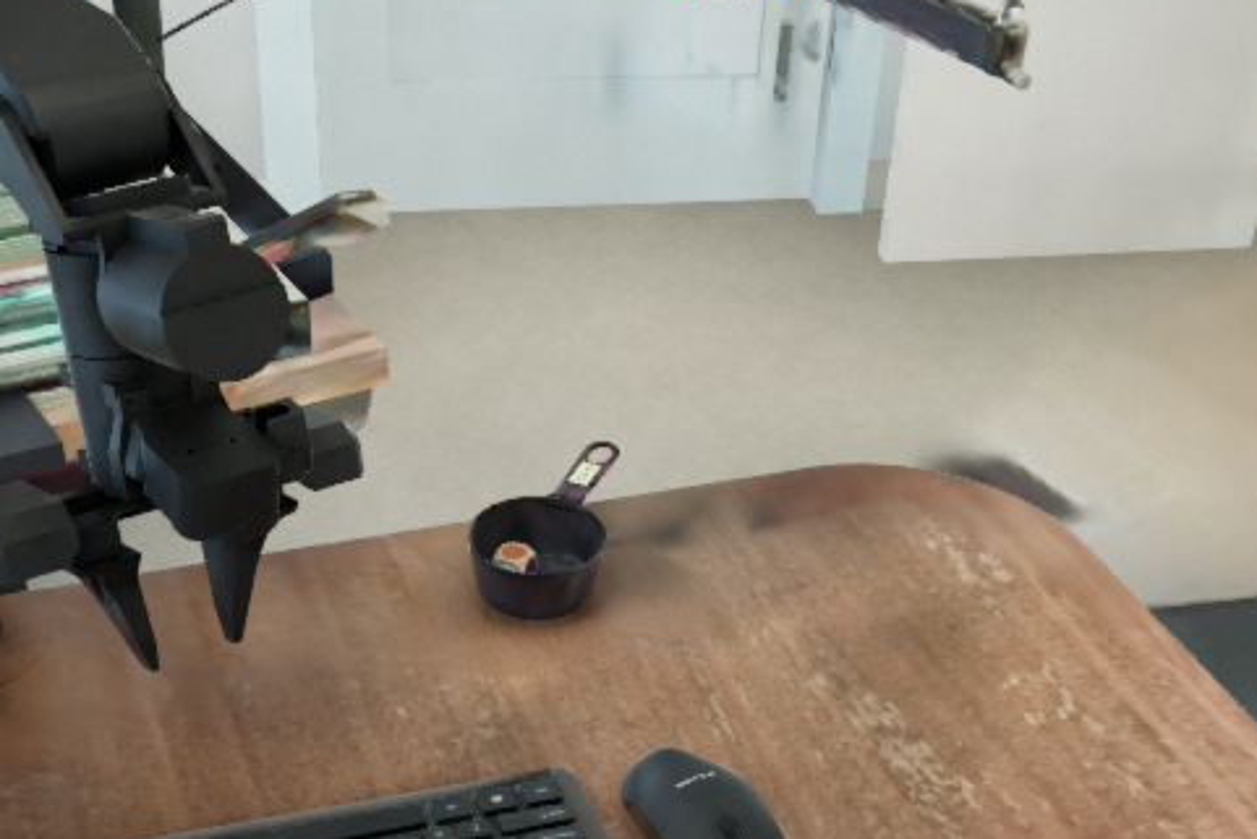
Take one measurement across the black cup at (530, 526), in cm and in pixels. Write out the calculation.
True size: about 8.0 cm
Endpoints: (473, 518), (605, 537)
Apparent size = sqrt((605 - 473)^2 + (537 - 518)^2) = 133 px
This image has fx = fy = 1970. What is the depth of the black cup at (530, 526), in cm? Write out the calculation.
Distance = focal length * true size / apparent size = 1970 * 8.0 / 133 = 118.5 cm
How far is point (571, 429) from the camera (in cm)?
276.1
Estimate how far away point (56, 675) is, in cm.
108.3
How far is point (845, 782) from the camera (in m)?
1.078
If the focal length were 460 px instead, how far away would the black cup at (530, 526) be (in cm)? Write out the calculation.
Distance = focal length * true size / apparent size = 460 * 8.0 / 133 = 27.7 cm
